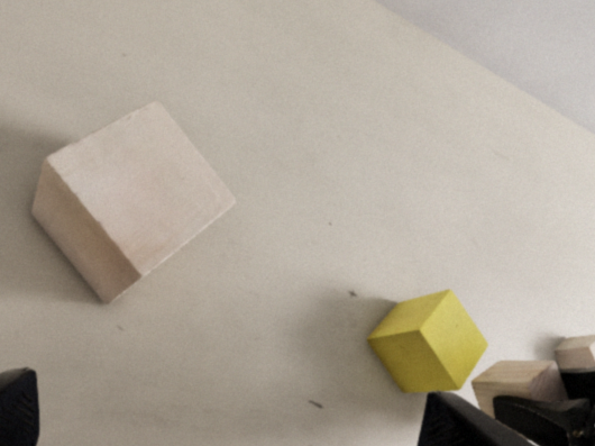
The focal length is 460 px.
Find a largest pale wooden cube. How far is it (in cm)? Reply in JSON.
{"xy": [146, 179], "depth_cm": 26.2}
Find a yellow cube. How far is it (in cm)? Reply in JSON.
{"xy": [427, 334], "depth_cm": 36.4}
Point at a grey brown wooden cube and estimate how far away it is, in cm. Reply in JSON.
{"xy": [504, 379], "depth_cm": 38.6}
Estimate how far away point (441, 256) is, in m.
0.494
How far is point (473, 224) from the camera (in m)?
0.537
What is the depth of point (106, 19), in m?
0.373
